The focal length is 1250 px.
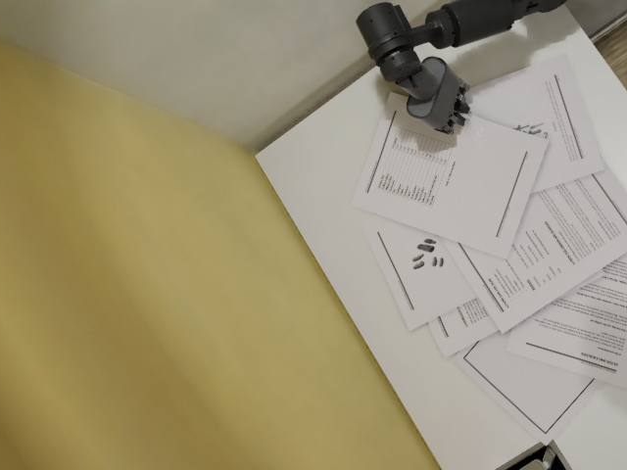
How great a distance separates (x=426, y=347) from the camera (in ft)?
6.976

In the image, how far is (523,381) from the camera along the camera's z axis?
2059 mm

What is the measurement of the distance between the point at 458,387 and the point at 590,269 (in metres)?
0.294

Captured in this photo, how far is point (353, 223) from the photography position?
7.210ft

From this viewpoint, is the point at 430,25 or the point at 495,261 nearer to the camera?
the point at 430,25

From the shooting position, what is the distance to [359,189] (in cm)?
219.8

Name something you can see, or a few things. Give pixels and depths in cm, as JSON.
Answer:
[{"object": "white sheet", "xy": [480, 203], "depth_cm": 210.5}]

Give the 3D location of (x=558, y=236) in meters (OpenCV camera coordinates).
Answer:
(0.403, 0.002, 2.057)

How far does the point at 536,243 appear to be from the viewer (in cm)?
206.9

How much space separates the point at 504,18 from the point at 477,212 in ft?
1.308

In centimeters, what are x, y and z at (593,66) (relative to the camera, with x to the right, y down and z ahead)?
(46.4, -28.0, 207.6)

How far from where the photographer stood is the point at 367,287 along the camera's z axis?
217.5 centimetres

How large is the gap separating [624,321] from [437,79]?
0.498 m

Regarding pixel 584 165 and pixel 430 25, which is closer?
pixel 430 25

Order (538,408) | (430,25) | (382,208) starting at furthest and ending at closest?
(382,208) > (538,408) > (430,25)

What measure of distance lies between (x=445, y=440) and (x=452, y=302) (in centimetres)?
23.2

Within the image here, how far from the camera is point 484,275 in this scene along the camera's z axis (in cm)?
209.6

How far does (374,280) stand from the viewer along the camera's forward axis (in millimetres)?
2172
